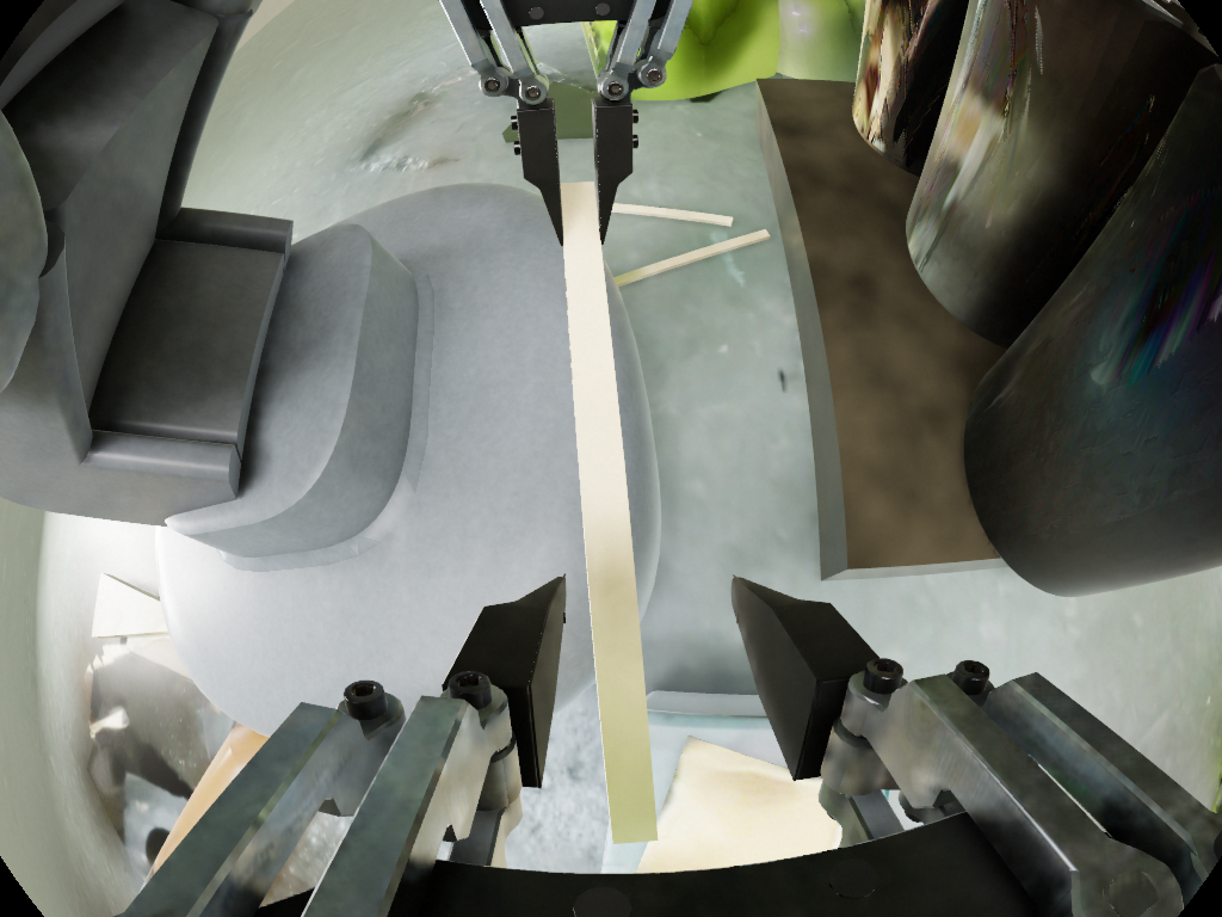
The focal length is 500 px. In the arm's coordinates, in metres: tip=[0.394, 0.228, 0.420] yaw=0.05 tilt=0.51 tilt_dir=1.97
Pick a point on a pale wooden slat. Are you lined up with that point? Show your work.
Pale wooden slat: pixel (616, 601)
Going straight down, the gripper lands at: (694, 615)
Error right in the picture ≈ -0.012 m
Error up in the picture ≈ -0.002 m
Picture right, in the arm's axes = (cos(yaw), sin(yaw)) = (cos(0.05), sin(0.05)) = (0.999, 0.050)
Picture up, in the arm's axes = (-sin(yaw), cos(yaw)) = (-0.050, 0.999)
Move = error right × picture right + error up × picture up = -0.012 × (0.999, 0.050) + (-0.002) × (-0.050, 0.999) = (-0.012, -0.003) m
Target = tip + move = (0.394, 0.228) + (-0.012, -0.003) = (0.382, 0.225) m
Length of the move = √((-0.012)² + (-0.003)²) = 0.012 m
Lined up (within 0.02 m)? 0.012 < 0.02, so yes
